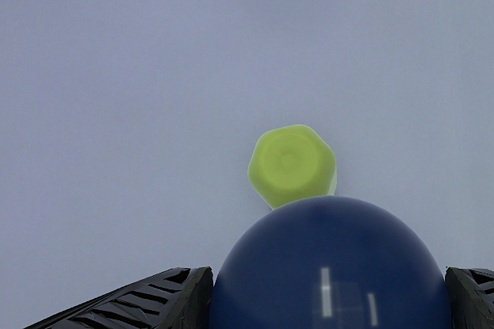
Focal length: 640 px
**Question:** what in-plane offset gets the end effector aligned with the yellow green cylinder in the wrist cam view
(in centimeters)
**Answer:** left 0.8; up 0.4

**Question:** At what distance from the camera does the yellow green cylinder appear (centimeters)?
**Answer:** 14.1

